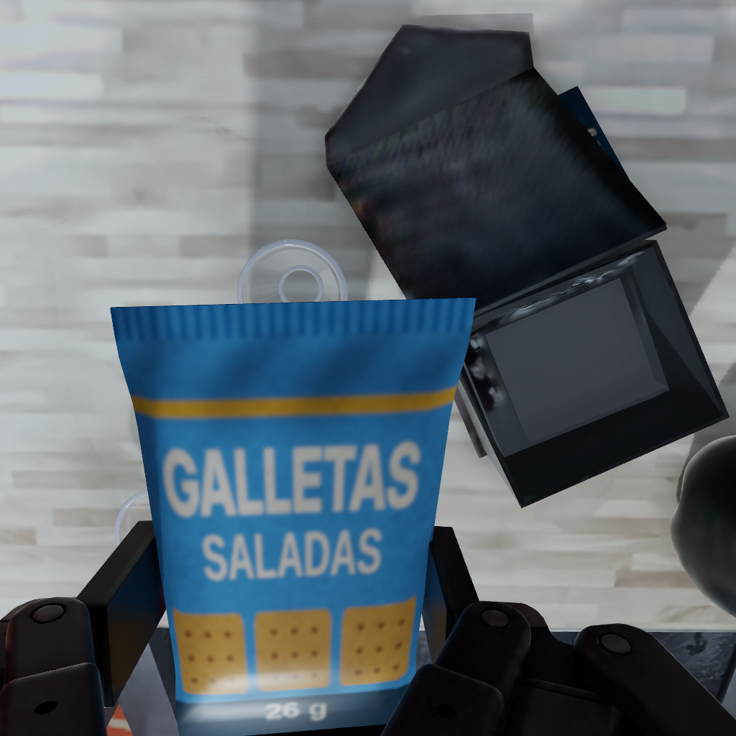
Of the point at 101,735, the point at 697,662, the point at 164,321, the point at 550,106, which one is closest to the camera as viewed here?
the point at 101,735

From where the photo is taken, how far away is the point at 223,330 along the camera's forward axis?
125 mm

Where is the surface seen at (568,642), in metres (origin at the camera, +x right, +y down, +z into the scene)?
(0.172, 0.235, 0.536)

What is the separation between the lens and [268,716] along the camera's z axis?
6.20 inches

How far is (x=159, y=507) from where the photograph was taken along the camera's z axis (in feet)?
0.45

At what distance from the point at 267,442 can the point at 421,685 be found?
0.193ft

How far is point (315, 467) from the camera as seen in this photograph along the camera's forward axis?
129 mm

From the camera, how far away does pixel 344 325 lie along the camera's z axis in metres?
0.12

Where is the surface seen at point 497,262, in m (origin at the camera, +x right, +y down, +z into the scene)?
(0.056, -0.045, 0.270)

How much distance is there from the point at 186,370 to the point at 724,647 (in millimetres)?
592

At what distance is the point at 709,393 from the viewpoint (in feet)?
0.91

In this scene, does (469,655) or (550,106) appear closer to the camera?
(469,655)

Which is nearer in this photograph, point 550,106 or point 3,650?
point 3,650

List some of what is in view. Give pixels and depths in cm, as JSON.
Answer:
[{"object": "blue cracker packet", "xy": [298, 620], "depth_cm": 14.2}]

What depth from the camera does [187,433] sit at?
0.13 m

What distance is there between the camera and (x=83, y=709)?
0.252 feet

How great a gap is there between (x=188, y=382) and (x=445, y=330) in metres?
0.05

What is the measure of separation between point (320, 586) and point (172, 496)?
3.8cm
